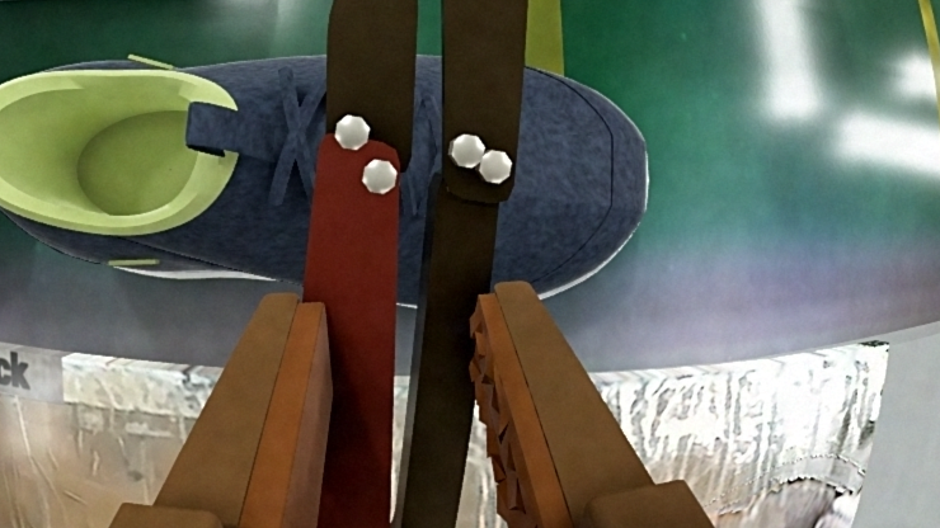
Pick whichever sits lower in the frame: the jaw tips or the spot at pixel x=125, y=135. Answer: the jaw tips
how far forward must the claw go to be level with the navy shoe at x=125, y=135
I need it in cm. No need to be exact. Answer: 15 centimetres
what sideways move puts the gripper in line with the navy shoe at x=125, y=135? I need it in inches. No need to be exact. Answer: left: 4 inches
